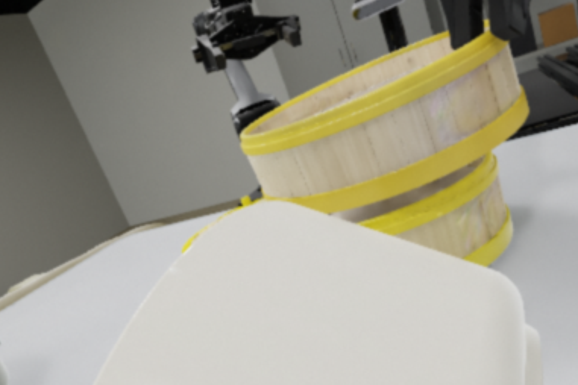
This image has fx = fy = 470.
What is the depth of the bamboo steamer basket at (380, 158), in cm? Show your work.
Real span ≈ 18.5 cm
Edge pixels: (259, 182), (515, 72)
Span in pixels = √((515 − 259)² + (182 − 72)²) = 279 px
Distance from the camera = focal length × real span / span in pixels = 470 × 18.5 / 279 = 31.2 cm
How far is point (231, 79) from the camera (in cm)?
97.3
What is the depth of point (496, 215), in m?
0.341
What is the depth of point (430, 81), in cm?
27.2
